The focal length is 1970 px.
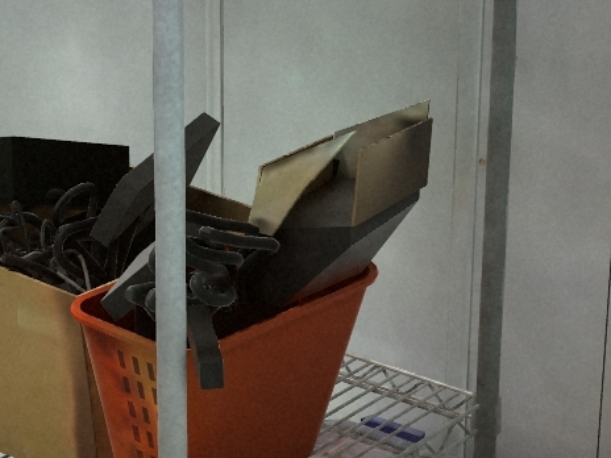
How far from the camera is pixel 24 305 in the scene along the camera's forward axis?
1909mm

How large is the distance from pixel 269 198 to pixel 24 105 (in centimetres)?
153.6

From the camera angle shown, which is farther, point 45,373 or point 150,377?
point 45,373

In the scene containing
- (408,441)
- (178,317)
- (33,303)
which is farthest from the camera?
(408,441)

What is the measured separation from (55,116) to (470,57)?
2.698 feet

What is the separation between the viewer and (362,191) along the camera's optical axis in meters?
1.79

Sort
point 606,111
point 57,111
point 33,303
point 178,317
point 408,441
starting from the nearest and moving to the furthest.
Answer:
point 178,317
point 33,303
point 606,111
point 408,441
point 57,111

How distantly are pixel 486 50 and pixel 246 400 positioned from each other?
1003 millimetres

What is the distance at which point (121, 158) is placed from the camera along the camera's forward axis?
216.1 cm

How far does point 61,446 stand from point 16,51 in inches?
55.97

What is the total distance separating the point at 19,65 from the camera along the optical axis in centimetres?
324.9

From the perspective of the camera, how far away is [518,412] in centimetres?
285.5

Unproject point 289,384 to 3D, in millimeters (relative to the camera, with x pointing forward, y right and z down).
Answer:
(1889, -16, 150)

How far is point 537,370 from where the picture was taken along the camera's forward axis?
281.3 centimetres

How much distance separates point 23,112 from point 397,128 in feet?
4.87

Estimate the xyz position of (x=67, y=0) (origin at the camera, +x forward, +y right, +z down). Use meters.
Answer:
(3.142, -0.381, -0.366)

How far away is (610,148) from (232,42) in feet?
2.09

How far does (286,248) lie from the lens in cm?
181.6

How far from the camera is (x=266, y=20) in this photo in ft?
9.57

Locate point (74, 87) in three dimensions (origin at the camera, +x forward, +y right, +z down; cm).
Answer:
(318.9, -37.6, -23.0)

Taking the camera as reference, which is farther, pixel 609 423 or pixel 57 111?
pixel 57 111

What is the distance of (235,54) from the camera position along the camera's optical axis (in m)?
2.97

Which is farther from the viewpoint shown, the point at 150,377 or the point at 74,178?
the point at 74,178
